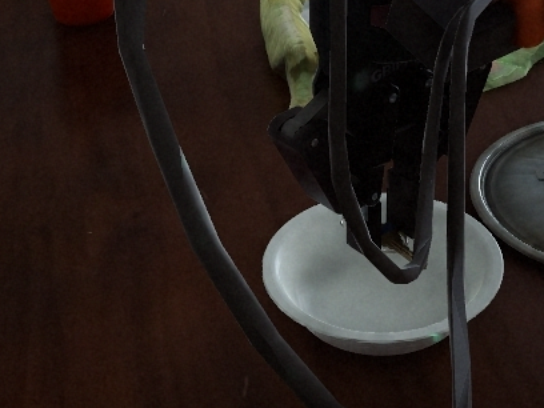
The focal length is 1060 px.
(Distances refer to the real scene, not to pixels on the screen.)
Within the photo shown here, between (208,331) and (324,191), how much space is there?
137 millimetres

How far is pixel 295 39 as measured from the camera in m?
0.810

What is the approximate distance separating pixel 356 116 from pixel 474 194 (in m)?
0.204

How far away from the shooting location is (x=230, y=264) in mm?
189

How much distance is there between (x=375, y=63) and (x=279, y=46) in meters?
0.343

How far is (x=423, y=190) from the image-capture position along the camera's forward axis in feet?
1.107

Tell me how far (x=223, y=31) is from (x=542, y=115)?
303 millimetres

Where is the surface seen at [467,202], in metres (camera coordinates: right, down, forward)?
(0.130, -0.001, 0.704)

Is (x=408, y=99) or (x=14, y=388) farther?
(x=14, y=388)

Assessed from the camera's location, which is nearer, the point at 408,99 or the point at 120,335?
the point at 408,99

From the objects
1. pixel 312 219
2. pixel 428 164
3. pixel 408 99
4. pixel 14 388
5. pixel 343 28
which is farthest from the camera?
pixel 312 219

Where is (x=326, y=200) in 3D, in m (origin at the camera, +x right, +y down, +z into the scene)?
(0.027, -0.002, 0.532)

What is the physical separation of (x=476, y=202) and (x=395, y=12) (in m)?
0.293

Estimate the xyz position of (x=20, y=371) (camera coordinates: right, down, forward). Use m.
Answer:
(-0.141, 0.094, 0.596)

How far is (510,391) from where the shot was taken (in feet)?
1.835

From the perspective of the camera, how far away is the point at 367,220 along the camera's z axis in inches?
22.13

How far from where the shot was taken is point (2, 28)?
0.979 m

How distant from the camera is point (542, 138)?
0.753m

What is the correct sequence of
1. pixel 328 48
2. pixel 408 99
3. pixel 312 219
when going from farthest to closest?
pixel 312 219, pixel 408 99, pixel 328 48

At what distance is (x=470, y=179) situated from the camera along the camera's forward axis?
28.57 inches

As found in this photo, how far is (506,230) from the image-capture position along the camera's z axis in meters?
0.662

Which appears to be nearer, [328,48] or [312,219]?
[328,48]
